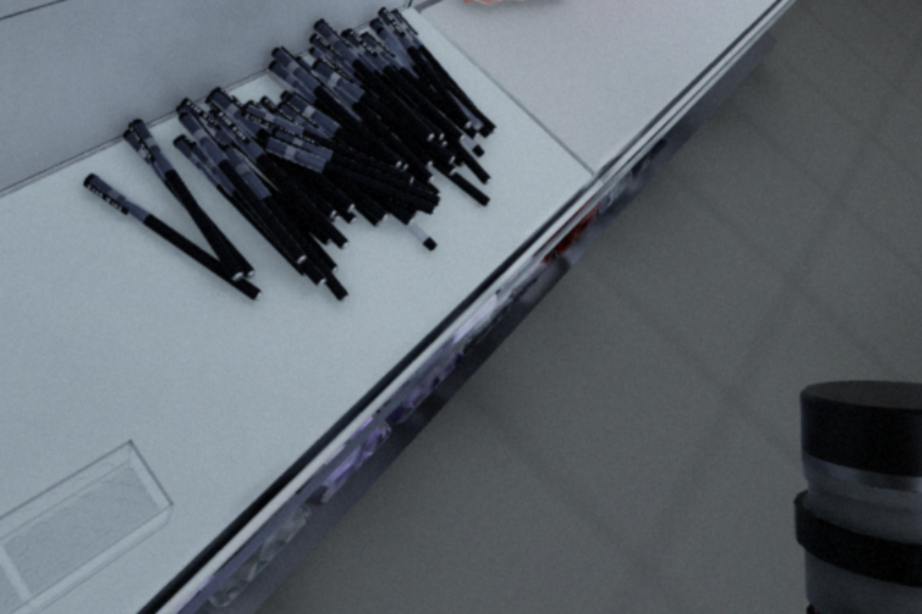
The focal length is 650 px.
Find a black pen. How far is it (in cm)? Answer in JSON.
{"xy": [286, 64], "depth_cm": 56.3}
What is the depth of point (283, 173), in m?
0.505
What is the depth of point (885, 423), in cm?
27.7
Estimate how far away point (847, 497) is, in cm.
29.2
